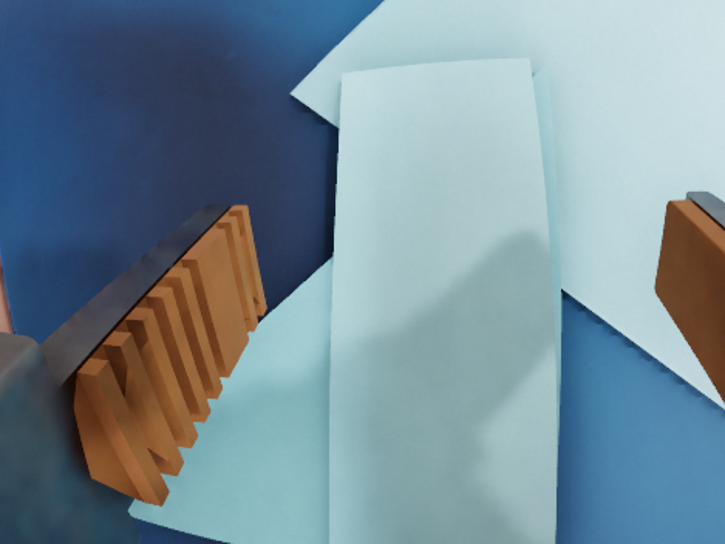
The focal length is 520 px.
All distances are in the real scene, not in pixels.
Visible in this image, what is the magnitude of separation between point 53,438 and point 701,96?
0.131 m

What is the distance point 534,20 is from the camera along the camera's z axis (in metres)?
0.108

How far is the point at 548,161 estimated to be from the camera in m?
0.098

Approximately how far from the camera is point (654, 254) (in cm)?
9.3

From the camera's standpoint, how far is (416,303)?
9.1 cm

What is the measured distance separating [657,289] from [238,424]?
0.079 metres

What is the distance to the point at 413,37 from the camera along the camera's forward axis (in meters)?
0.112

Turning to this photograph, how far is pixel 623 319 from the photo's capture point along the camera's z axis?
92 mm

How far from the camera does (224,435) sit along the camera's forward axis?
0.327ft

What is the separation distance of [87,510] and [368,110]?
0.294ft

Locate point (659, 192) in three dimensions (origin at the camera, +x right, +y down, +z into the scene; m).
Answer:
(0.062, -0.015, 0.095)

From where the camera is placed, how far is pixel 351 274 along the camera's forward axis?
9.8 centimetres

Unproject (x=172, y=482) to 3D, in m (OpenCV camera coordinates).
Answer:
(-0.040, 0.045, 0.100)

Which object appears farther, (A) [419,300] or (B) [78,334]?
(A) [419,300]

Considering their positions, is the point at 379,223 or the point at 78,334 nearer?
the point at 78,334

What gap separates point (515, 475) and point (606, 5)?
0.355ft
